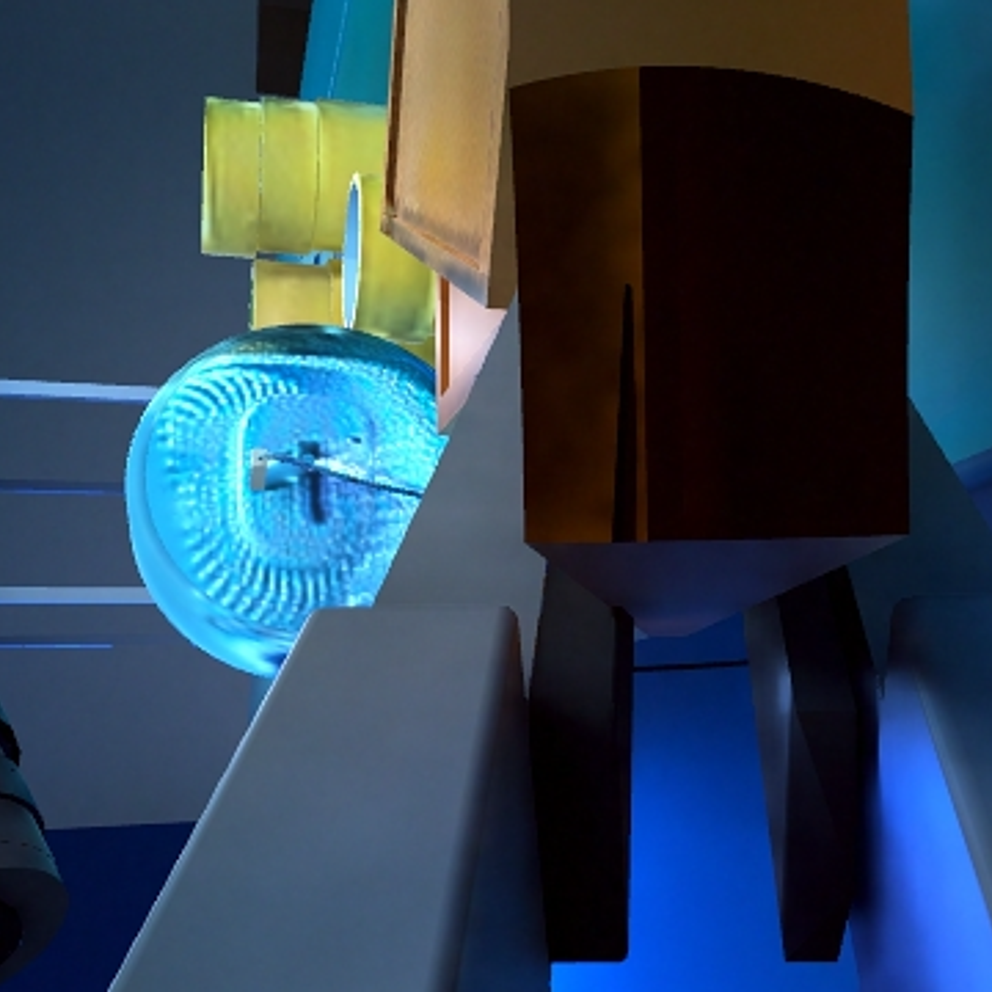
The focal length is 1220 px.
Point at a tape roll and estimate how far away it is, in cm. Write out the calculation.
Pixel: (296, 147)
Opposite edges: (285, 253), (291, 99)
Apparent size = √((291 - 285)² + (253 - 99)²) = 154 px
Real size ≈ 8.3 cm
Depth = focal length · real size / apparent size = 1220 · 8.3 / 154 = 65.8 cm
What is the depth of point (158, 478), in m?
0.522
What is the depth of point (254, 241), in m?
0.671
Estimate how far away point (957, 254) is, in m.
0.228
